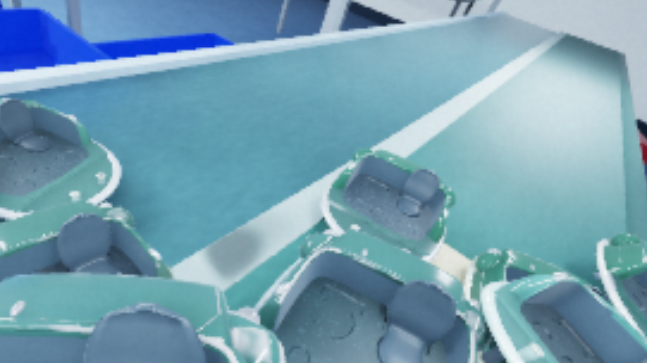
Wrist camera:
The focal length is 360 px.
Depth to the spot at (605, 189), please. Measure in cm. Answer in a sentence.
Seen from the camera, the spot at (605, 189) lies at a depth of 84.0 centimetres.
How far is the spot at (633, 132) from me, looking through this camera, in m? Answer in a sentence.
The spot at (633, 132) appears at a camera distance of 1.289 metres.
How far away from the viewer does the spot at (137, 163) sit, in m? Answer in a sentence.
The spot at (137, 163) appears at a camera distance of 0.444 metres.
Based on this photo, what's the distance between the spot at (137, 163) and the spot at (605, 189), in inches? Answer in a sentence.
The distance from the spot at (137, 163) to the spot at (605, 189) is 34.7 inches.
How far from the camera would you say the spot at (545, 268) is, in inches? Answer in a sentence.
The distance between the lens and the spot at (545, 268) is 16.3 inches.
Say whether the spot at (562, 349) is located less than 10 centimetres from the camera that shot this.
No.
